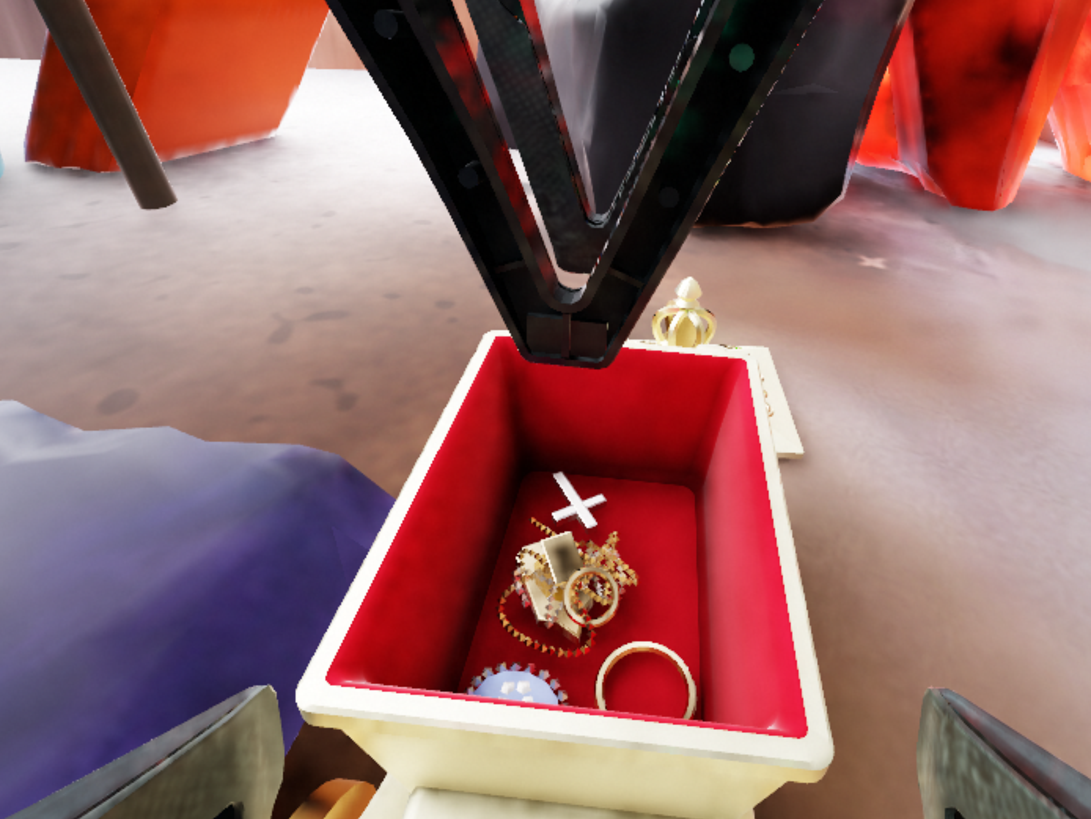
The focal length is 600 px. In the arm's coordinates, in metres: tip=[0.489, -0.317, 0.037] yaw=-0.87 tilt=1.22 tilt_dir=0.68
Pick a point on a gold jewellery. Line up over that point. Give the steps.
Gold jewellery: at (568, 577)
Where the gripper would land: (590, 769)
Error right in the image ≈ -0.006 m
Error up in the image ≈ 0.038 m
Image right, in the arm's axes = (cos(yaw), sin(yaw)) = (cos(-0.87), sin(-0.87)) = (0.645, -0.764)
Image up, in the arm's axes = (-sin(yaw), cos(yaw)) = (0.764, 0.645)
Move = error right × image right + error up × image up = -0.006 × (0.645, -0.764) + 0.038 × (0.764, 0.645) = (0.025, 0.029) m
New position = tip + move = (0.489, -0.317) + (0.025, 0.029) = (0.514, -0.288) m
Distance to move = √(0.025² + 0.029²) = 0.038 m
Lined up to begin with (within 0.02 m)? 0.038 ≥ 0.02, so no
